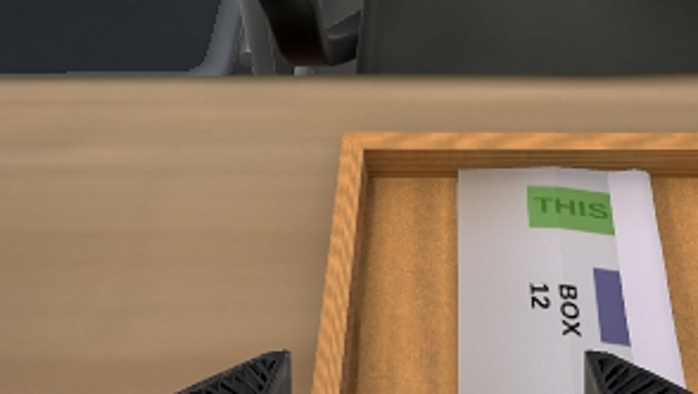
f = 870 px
Q1. How do the spot at (195, 58) and the spot at (345, 250) compare, which is closer to the camera?
A1. The spot at (345, 250).

Q2. Looking at this photo, what's the depth of the spot at (385, 15)? In centimetres, please.
A2. About 89.3 centimeters.

Q3. What is the distance between the camera and the spot at (433, 183)? In centimetres, please.
A3. About 32.6 centimeters.

